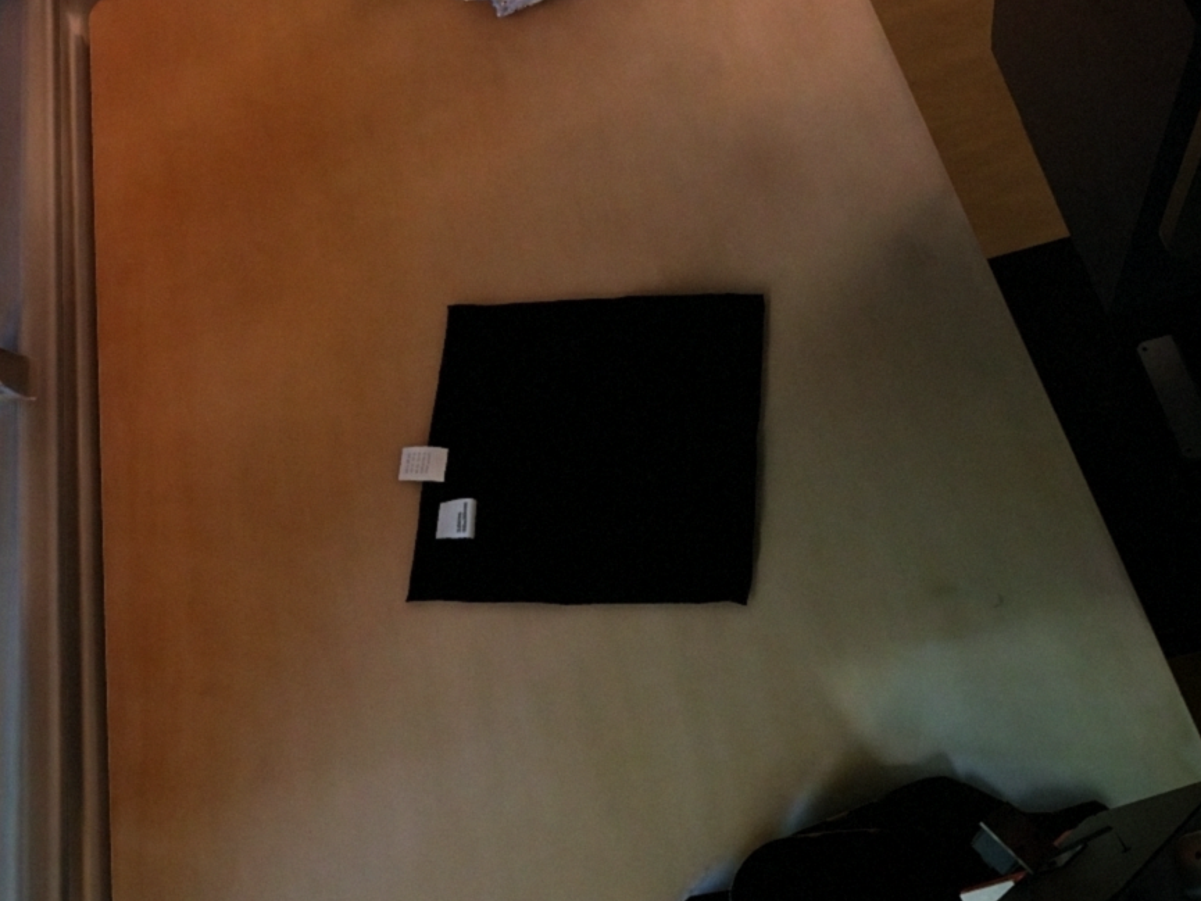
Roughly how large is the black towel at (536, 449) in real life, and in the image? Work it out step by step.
True span ≈ 33.8 cm
Edges: (402, 449), (756, 449)
Apparent span = 756 − 402 = 354 px
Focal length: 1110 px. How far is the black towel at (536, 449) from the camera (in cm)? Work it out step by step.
Distance from the camera = focal length × true span ÷ apparent span = 1110 × 33.8 ÷ 354 = 106.0 cm
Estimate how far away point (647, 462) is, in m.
1.021
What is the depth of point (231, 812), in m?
0.974
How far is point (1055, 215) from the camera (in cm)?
188.7
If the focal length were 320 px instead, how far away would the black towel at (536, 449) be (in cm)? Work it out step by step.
Distance from the camera = focal length × true span ÷ apparent span = 320 × 33.8 ÷ 354 = 30.6 cm
